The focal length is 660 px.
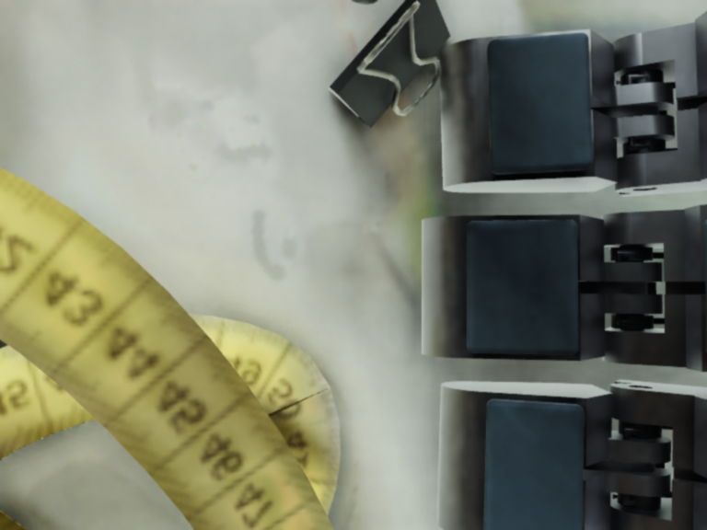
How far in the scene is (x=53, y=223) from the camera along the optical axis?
0.080m

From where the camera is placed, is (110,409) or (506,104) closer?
(110,409)

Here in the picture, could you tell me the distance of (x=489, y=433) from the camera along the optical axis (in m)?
0.108

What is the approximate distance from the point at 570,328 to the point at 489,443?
0.90 inches

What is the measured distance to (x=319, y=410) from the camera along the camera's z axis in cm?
12.3

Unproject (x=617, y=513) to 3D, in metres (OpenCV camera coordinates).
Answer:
(0.045, 0.043, 0.114)

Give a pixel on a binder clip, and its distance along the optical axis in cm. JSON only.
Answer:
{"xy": [375, 80], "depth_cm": 12.6}

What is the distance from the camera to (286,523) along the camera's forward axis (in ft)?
0.325

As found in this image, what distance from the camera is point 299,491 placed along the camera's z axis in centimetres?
9.9

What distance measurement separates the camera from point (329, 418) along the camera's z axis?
0.404ft

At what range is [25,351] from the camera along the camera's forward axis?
0.078 m

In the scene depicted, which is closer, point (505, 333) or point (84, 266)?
point (84, 266)

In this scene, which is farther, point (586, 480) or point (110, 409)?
point (586, 480)

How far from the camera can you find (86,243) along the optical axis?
3.21 inches

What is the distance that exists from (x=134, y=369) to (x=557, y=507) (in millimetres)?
69

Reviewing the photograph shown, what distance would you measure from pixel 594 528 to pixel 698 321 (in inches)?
1.49

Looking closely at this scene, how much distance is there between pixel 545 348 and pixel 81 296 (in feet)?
0.231

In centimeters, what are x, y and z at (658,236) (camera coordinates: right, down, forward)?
(5.2, -0.5, 11.2)
